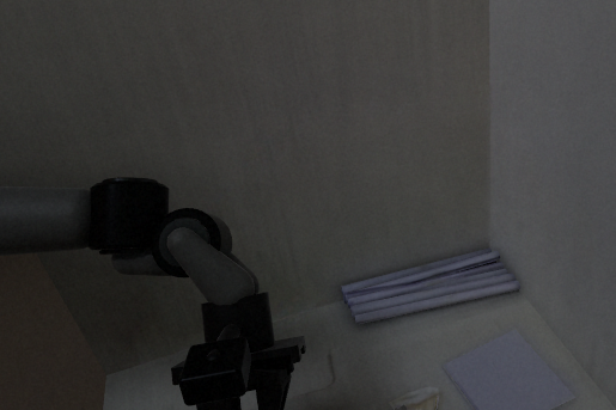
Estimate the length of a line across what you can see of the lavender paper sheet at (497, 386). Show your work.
True size ≈ 9.7 cm
Opposite edges: (468, 401), (546, 363)
Size in the image = √((546 − 468)² + (401 − 363)²) = 87 px
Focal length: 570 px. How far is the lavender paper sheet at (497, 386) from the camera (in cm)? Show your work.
Distance from the camera = focal length × true size / size in the image = 570 × 9.7 / 87 = 63.6 cm
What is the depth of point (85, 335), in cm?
63.6
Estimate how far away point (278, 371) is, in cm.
46.3
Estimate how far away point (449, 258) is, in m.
0.756
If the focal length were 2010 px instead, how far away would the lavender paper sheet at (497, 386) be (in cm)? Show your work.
Distance from the camera = focal length × true size / size in the image = 2010 × 9.7 / 87 = 224.1 cm
